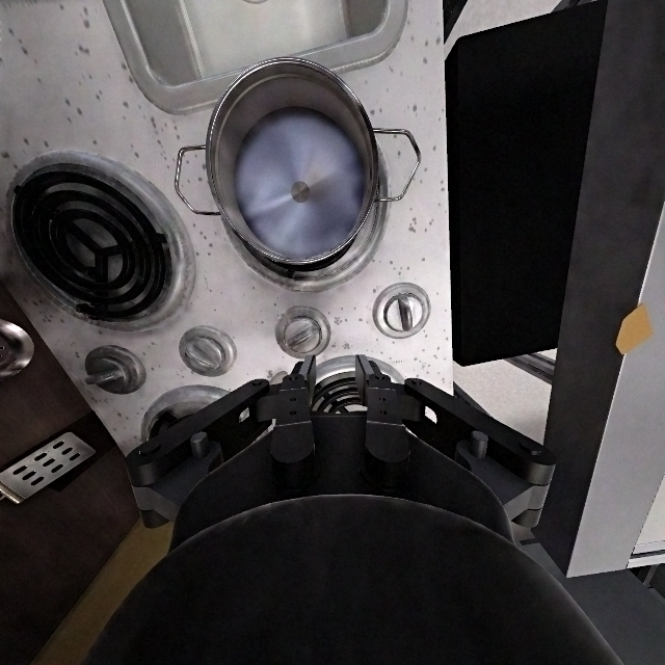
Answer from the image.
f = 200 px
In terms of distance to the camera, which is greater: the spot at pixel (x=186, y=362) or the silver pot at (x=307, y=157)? The spot at pixel (x=186, y=362)
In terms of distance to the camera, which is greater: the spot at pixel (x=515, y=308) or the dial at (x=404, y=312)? The spot at pixel (x=515, y=308)
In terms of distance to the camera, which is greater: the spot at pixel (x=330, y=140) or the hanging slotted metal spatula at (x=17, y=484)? The hanging slotted metal spatula at (x=17, y=484)
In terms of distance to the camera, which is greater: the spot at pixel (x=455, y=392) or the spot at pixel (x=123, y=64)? The spot at pixel (x=455, y=392)
